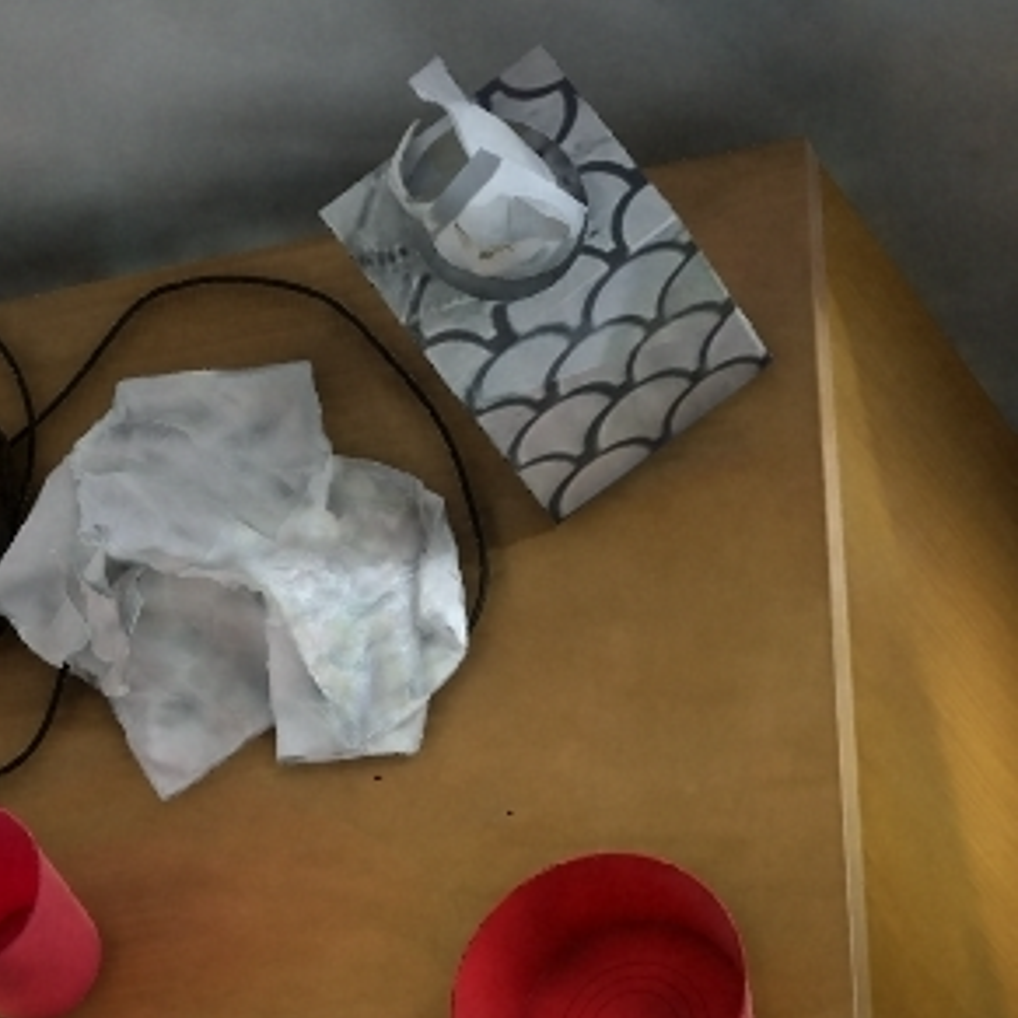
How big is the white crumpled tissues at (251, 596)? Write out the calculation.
Real size ≈ 19.7 cm
Endpoints: (89, 430), (406, 755)
Size in the image = √((406 − 89)² + (755 − 430)²) = 454 px
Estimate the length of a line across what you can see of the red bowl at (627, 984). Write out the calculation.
Real size ≈ 11.5 cm
Endpoints: (455, 984), (748, 984)
Size in the image = 748 − 455 = 293 px
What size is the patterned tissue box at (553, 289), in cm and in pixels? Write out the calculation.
Real size ≈ 16.7 cm
Endpoints: (430, 126), (667, 440)
Size in the image = √((667 − 430)² + (440 − 126)²) = 393 px
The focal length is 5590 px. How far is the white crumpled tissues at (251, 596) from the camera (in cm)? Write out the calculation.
Depth = focal length × real size ÷ size in the image = 5590 × 19.7 ÷ 454 = 242.6 cm
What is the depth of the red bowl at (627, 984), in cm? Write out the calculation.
Depth = focal length × real size ÷ size in the image = 5590 × 11.5 ÷ 293 = 219.4 cm
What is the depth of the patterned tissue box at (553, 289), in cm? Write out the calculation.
Depth = focal length × real size ÷ size in the image = 5590 × 16.7 ÷ 393 = 237.5 cm
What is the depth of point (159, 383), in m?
2.365
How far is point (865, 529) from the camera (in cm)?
232.9
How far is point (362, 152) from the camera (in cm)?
245.6
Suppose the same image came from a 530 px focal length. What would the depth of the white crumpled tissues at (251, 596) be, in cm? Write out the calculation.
Depth = focal length × real size ÷ size in the image = 530 × 19.7 ÷ 454 = 23.0 cm
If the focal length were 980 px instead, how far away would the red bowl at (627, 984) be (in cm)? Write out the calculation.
Depth = focal length × real size ÷ size in the image = 980 × 11.5 ÷ 293 = 38.5 cm
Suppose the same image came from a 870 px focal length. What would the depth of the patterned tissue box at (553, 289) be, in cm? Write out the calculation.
Depth = focal length × real size ÷ size in the image = 870 × 16.7 ÷ 393 = 37.0 cm
